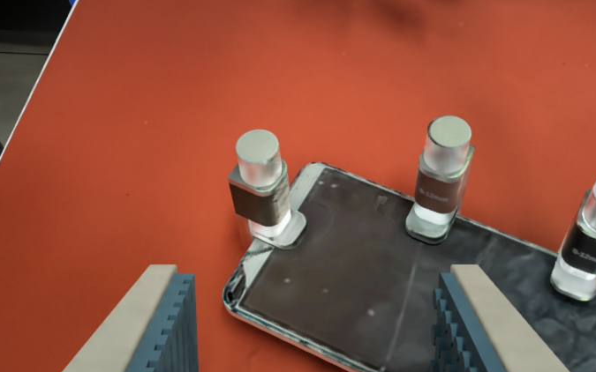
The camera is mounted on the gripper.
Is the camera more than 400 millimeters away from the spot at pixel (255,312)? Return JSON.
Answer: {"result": false}
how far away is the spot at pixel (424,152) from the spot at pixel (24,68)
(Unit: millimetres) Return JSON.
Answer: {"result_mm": 1380}
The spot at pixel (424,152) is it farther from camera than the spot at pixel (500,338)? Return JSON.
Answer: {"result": true}
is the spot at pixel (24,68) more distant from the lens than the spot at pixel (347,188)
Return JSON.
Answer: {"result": true}
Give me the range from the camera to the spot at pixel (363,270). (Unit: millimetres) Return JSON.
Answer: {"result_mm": 271}
